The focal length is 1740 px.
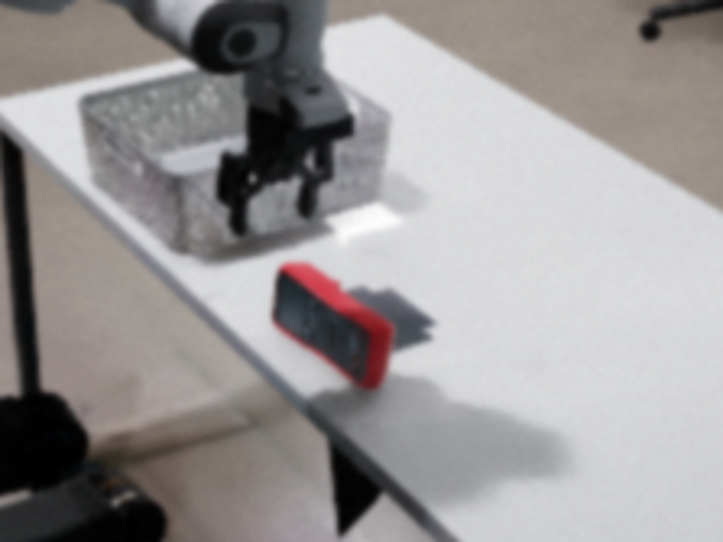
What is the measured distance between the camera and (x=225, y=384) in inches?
134.91

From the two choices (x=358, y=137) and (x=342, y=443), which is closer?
(x=342, y=443)

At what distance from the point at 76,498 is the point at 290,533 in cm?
88.4

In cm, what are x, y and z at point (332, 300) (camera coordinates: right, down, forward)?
(-3.5, 3.5, 209.3)

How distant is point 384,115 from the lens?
96.86 inches

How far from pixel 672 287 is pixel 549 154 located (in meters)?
0.404

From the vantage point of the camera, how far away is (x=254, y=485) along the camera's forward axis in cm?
314.9

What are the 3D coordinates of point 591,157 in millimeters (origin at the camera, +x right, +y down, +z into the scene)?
(344, -170, 2654)

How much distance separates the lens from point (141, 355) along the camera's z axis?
11.491 feet

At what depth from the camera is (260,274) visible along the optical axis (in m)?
2.308

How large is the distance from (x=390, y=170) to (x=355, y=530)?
2.505ft

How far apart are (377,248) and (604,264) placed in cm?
30.4

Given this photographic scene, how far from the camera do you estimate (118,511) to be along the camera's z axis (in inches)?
86.80

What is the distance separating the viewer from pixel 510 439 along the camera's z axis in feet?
6.593

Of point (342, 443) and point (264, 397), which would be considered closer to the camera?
point (342, 443)

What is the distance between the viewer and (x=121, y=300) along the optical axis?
3685mm

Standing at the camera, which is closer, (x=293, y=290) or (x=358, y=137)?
(x=293, y=290)
